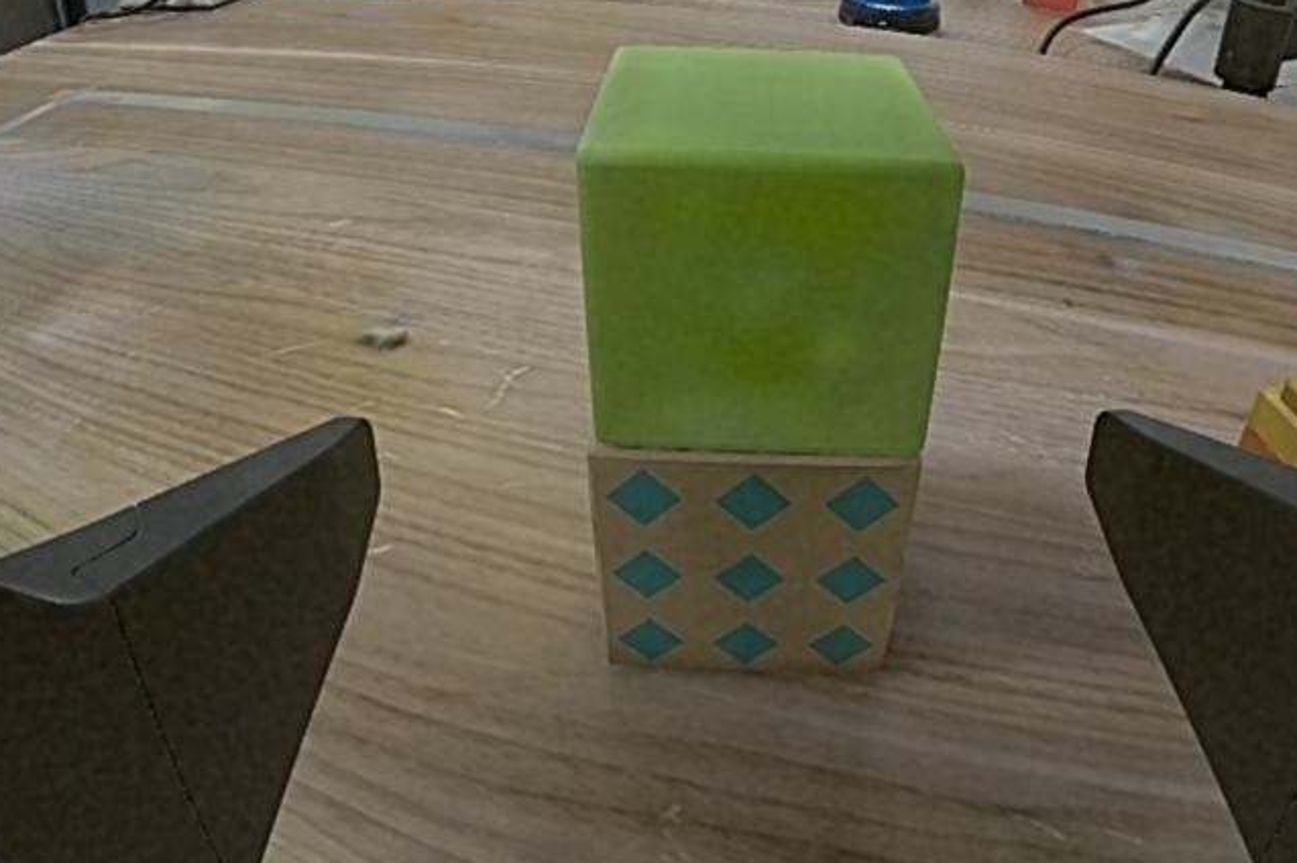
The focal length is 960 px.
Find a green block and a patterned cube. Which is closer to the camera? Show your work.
Green block: at (754, 235), depth ~ 13.3 cm
Patterned cube: at (772, 579), depth ~ 16.7 cm
Comparison: 13.3 < 16.7
Answer: green block
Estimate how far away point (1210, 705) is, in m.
0.083
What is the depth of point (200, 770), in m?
0.065
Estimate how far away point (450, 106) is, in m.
0.467
